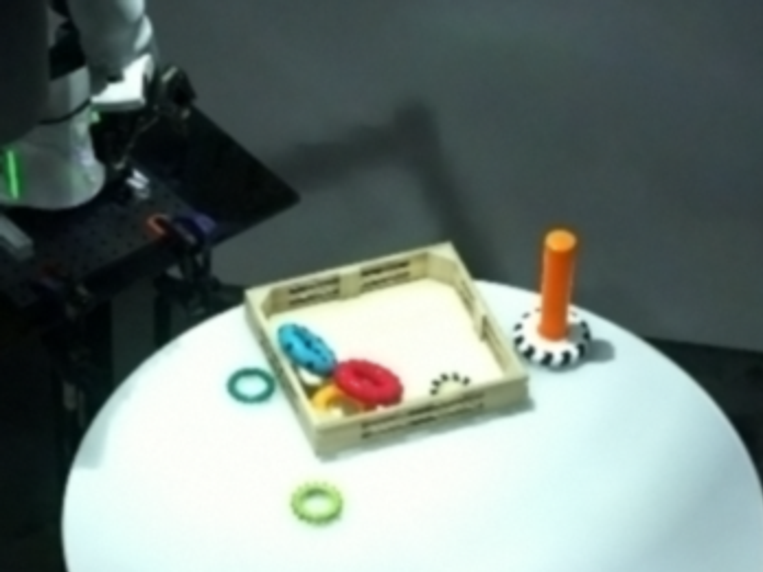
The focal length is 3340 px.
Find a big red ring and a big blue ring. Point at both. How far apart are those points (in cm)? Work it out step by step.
Big red ring: pixel (384, 380), depth ≈ 443.9 cm
Big blue ring: pixel (310, 356), depth ≈ 440.2 cm
Offset across the image ≈ 10.0 cm
Depth offset = 443.9 - 440.2 = 3.7 cm
Distance = sqrt(offset across the image^2 + depth offset^2) = sqrt(10.0^2 + 3.7^2) = 10.7 cm
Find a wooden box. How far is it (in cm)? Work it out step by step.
Location: (397, 321)
Edges: (274, 375), (495, 318)
Size in the image = sqrt((495 - 274)^2 + (375 - 318)^2) = 228 px
True size ≈ 31.0 cm
Distance from the camera = focal length * true size / size in the image = 3340 * 31.0 / 228 = 454.1 cm
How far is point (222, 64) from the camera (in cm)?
578.8
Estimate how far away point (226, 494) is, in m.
4.305
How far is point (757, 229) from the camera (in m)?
5.959
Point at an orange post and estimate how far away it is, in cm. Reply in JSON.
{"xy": [560, 329], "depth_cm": 452.0}
